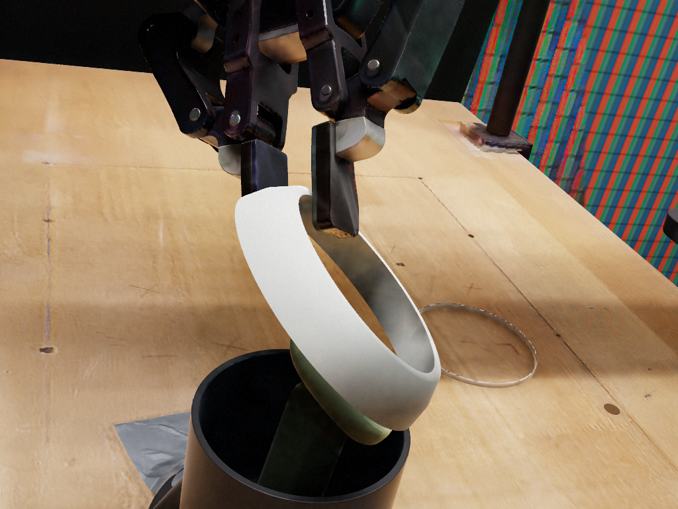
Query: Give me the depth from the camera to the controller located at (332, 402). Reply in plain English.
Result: 10.1 in or so.
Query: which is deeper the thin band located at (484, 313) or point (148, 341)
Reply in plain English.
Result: The thin band located at (484, 313) is more distant.
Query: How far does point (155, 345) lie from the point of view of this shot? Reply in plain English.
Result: Its depth is about 16.0 in.
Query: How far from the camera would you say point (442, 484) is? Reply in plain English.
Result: I'd estimate 14.1 in.
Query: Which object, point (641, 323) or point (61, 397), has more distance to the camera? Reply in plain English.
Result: The more distant is point (641, 323).
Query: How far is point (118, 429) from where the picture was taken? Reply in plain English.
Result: Maybe 13.7 in.
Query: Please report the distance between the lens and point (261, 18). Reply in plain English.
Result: The camera is 11.3 in from point (261, 18).
